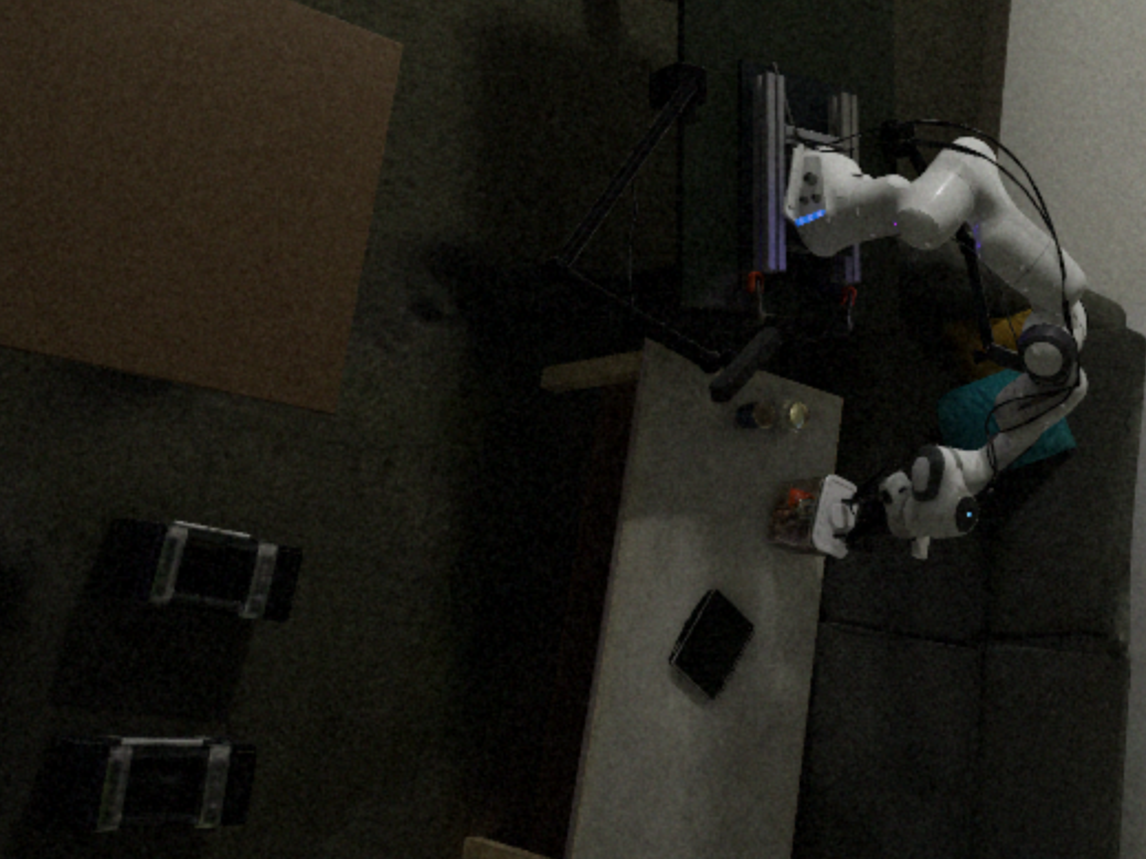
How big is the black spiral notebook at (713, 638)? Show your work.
Physical span ≈ 18.3 cm
Endpoints: (689, 682), (733, 605)
Apparent span = √((733 - 689)² + (682 - 605)²) = 89 px
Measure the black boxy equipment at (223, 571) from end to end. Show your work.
Physical span ≈ 33.8 cm
Endpoints: (101, 554), (295, 582)
Apparent span = √((295 - 101)² + (582 - 554)²) = 196 px
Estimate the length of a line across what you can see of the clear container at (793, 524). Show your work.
Physical span ≈ 15.5 cm
Endpoints: (792, 481), (798, 553)
Apparent span = √((798 - 792)² + (553 - 481)²) = 72 px
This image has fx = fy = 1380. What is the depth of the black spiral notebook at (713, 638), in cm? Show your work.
Distance from the camera = focal length · physical span / apparent span = 1380 · 18.3 / 89 = 283.8 cm
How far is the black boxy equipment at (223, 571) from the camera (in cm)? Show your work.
Distance from the camera = focal length · physical span / apparent span = 1380 · 33.8 / 196 = 238.0 cm
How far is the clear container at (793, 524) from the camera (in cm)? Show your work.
Distance from the camera = focal length · physical span / apparent span = 1380 · 15.5 / 72 = 297.1 cm
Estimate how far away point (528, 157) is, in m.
3.234
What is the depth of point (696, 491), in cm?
287.3
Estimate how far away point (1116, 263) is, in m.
3.818
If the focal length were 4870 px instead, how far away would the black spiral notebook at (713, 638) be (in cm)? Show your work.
Distance from the camera = focal length · physical span / apparent span = 4870 · 18.3 / 89 = 1001.4 cm
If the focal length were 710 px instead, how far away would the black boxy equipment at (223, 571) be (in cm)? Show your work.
Distance from the camera = focal length · physical span / apparent span = 710 · 33.8 / 196 = 122.4 cm
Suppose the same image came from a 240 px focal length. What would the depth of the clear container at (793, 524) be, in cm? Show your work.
Distance from the camera = focal length · physical span / apparent span = 240 · 15.5 / 72 = 51.7 cm
